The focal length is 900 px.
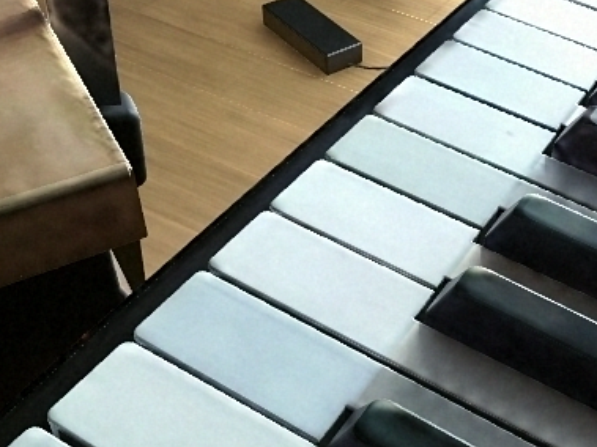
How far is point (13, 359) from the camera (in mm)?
289

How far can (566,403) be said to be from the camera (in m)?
0.182

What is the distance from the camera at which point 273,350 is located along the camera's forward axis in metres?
0.194

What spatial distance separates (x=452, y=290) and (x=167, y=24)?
162.6 centimetres

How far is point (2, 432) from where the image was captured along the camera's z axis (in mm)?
205

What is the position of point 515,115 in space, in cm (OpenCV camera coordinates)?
(6.2, -3.1, 25.2)

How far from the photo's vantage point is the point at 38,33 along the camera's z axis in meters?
0.299

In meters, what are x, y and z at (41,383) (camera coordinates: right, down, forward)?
(-0.055, 0.035, 0.213)

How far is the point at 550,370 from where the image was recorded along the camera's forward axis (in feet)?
0.602

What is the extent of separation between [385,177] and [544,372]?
0.070 m

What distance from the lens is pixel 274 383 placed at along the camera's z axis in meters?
0.188

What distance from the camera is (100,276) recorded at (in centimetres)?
28.3

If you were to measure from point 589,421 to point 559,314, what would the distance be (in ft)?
0.074

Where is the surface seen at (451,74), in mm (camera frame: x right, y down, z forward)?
(46, -45, 265)

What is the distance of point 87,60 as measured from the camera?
12.80 inches
